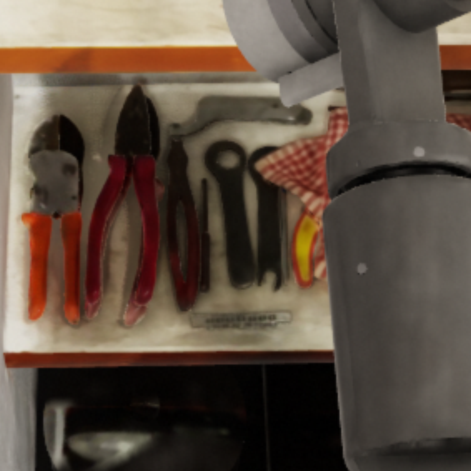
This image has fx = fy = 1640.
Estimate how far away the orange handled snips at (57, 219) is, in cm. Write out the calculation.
Actual size ≈ 5.2 cm
Endpoints: (21, 218), (81, 220)
Size in the image = √((81 - 21)² + (220 - 218)²) = 60 px
Distance from the camera = focal length · actual size / size in the image = 1640 · 5.2 / 60 = 142.1 cm
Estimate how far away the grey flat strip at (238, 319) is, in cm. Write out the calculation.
Actual size ≈ 8.5 cm
Endpoints: (191, 322), (292, 317)
Size in the image = √((292 - 191)² + (322 - 317)²) = 101 px
Distance from the camera = focal length · actual size / size in the image = 1640 · 8.5 / 101 = 138.0 cm
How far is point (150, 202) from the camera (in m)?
1.388
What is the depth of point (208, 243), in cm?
141.1
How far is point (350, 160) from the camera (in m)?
0.765
